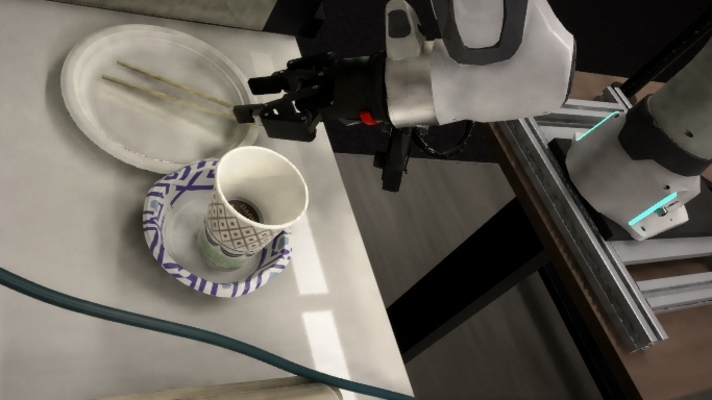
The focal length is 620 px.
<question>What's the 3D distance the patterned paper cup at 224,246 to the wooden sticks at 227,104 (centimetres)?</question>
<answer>about 22 centimetres</answer>
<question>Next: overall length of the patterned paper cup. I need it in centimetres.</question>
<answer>about 12 centimetres</answer>
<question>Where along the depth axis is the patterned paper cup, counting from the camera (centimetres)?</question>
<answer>about 58 centimetres</answer>
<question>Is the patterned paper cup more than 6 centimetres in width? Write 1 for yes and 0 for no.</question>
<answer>1</answer>
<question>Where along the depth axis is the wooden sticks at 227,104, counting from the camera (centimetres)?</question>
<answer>about 74 centimetres</answer>
